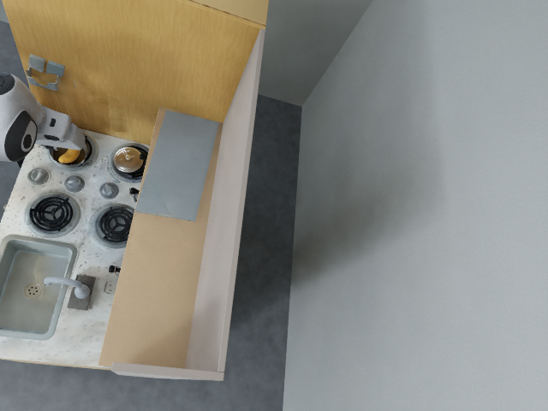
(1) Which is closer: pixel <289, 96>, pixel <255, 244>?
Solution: pixel <255, 244>
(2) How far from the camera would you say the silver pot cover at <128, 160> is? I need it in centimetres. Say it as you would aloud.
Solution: one hundred nineteen centimetres
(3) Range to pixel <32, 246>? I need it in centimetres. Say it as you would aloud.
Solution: one hundred seven centimetres
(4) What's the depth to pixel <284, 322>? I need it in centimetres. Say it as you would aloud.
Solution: one hundred ninety-three centimetres
